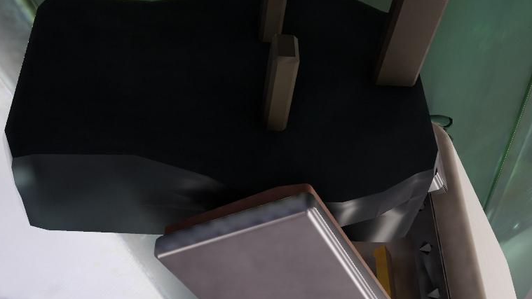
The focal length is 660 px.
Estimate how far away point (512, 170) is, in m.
0.87
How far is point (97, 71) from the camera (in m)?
0.11
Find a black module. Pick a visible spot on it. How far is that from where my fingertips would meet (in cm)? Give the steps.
Where the fingertips would meet: pixel (232, 205), depth ≈ 8.5 cm
Black module: pixel (125, 118), depth ≈ 10.8 cm
Ahead = object depth - fingertip depth = 10.8 - 8.5 = 2.3 cm
Right of the fingertips ≈ -1.8 cm
Down from the fingertips ≈ -1.5 cm
Distance = √(ahead² + right² + down²) = √(2.3² + (-1.8)² + (-1.5)²) = 3.3 cm
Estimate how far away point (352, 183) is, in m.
0.10
